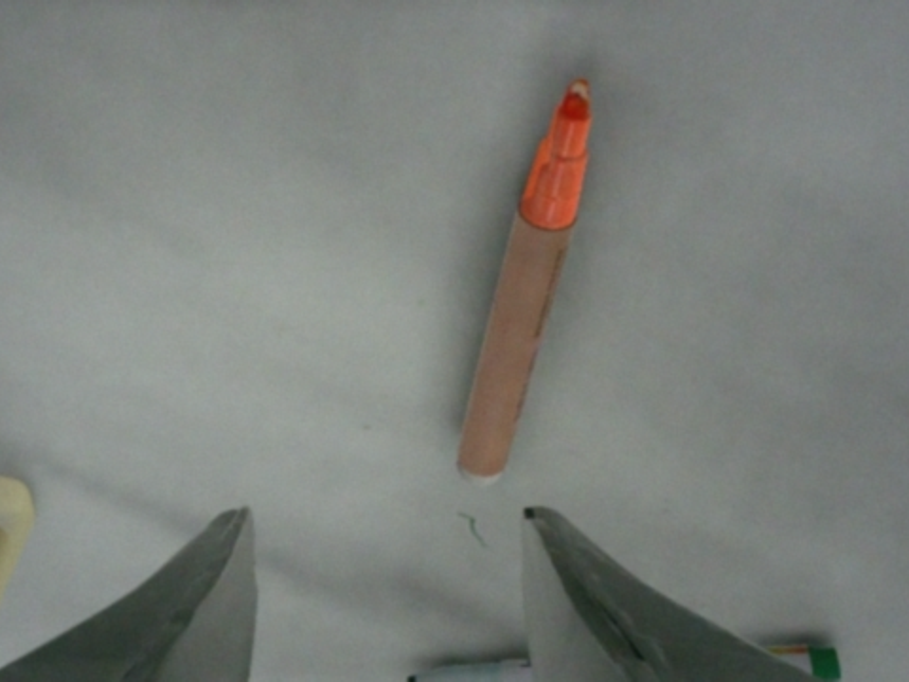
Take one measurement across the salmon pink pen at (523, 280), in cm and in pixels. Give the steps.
Actual size: about 1.1 cm
Edges: (500, 274), (556, 289)
Size in the image = sqrt((556 - 500)^2 + (289 - 274)^2) = 58 px
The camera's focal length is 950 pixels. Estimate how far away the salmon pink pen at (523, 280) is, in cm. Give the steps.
Depth = focal length * actual size / size in the image = 950 * 1.1 / 58 = 18.0 cm
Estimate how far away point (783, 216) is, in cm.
17.3
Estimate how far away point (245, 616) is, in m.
0.140
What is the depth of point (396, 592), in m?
0.286
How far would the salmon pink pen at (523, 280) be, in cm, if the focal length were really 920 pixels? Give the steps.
Depth = focal length * actual size / size in the image = 920 * 1.1 / 58 = 17.4 cm
